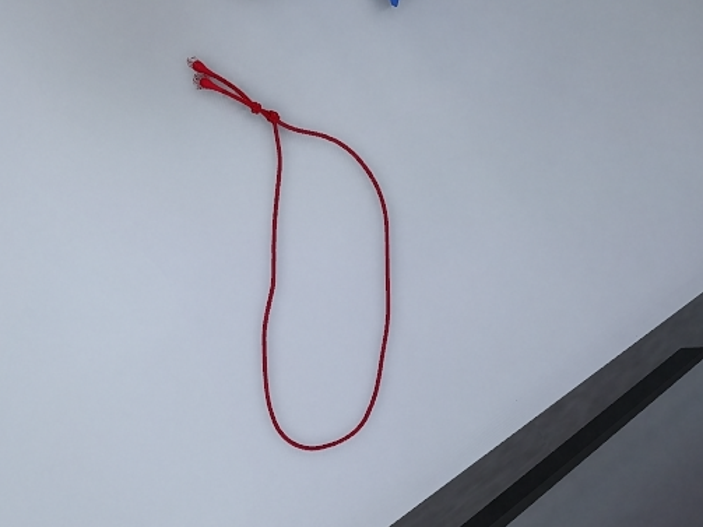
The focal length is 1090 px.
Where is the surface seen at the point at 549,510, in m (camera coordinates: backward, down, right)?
(-1.530, 0.343, 0.274)

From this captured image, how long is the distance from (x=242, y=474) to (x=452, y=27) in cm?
35.3

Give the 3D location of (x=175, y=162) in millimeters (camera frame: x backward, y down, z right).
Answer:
(-698, -65, -114)

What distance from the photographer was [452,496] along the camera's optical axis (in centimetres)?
159.1

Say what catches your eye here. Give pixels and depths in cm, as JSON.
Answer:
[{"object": "red cord", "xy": [256, 108], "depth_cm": 71.1}]

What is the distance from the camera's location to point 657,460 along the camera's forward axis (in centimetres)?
150.3

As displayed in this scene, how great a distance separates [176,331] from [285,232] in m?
0.100

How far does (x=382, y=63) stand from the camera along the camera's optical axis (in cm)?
76.9

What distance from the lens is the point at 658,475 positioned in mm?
1462

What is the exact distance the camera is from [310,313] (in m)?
0.729

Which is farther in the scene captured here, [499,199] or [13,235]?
[499,199]

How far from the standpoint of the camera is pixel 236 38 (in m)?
0.723

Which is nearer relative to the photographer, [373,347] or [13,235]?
[13,235]

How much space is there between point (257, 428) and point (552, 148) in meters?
0.309

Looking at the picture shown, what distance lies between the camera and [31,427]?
0.644 meters

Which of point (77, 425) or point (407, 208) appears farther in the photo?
point (407, 208)

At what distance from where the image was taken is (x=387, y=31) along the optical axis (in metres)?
0.773

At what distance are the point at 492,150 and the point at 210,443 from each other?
29.7 cm
